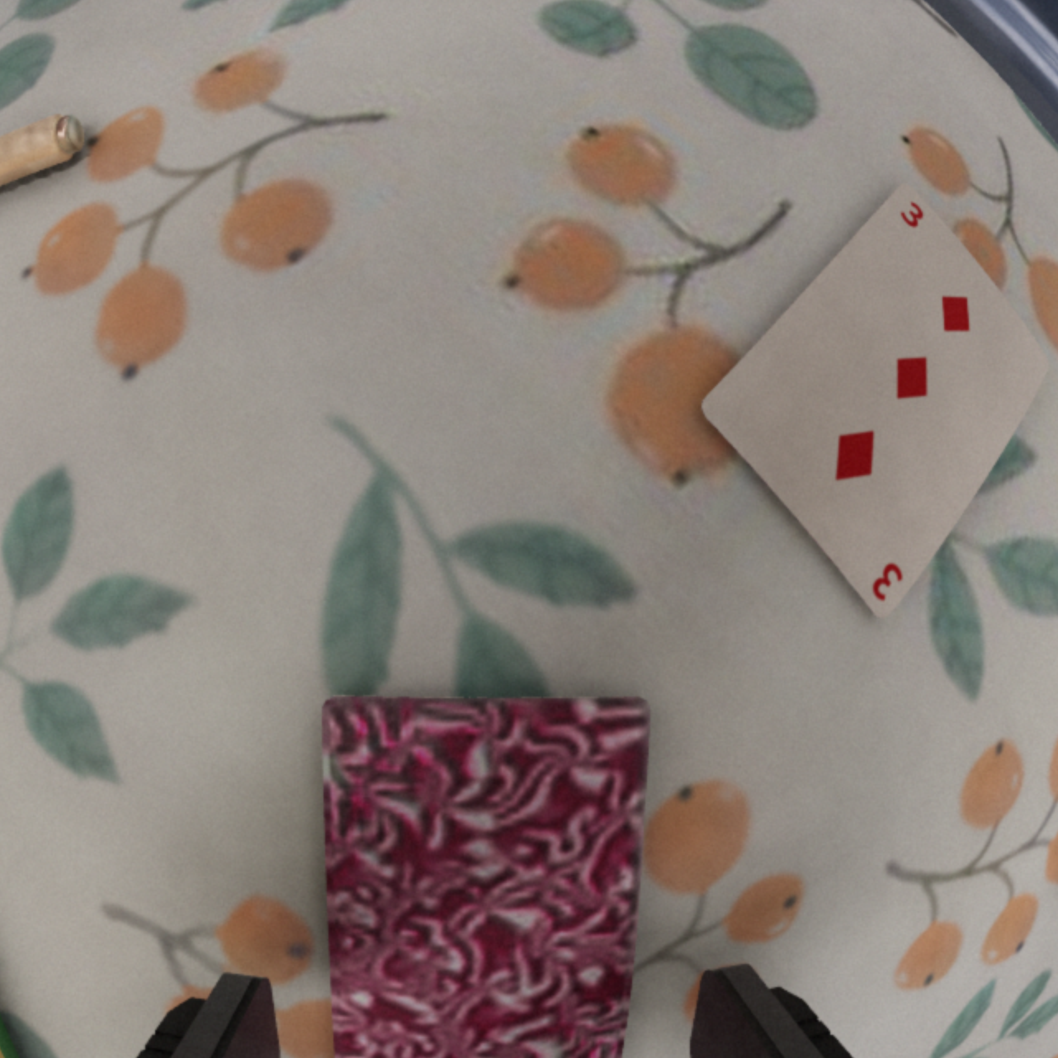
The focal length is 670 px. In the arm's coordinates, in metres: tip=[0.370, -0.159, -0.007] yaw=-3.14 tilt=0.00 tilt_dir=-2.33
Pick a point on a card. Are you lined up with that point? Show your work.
Card: at (494, 837)
Going straight down, the gripper lands at: (483, 972)
Error right in the image: about 0.001 m
Error up in the image: about 0.028 m
Image right, in the arm's axes = (cos(yaw), sin(yaw)) = (cos(-3.14), sin(-3.14)) = (-1.000, -0.002)
Image up, in the arm's axes = (-sin(yaw), cos(yaw)) = (0.002, -1.000)
Move = error right * image right + error up * image up = 0.001 * (-1.000, -0.002) + 0.028 * (0.002, -1.000) = (-0.001, -0.028) m
Goal = tip + move = (0.370, -0.159) + (-0.001, -0.028) = (0.369, -0.187) m
Length of the move = sqrt((-0.001)^2 + (-0.028)^2) = 0.028 m
Lined up (within 0.02 m)? 0.028 >= 0.02, so no
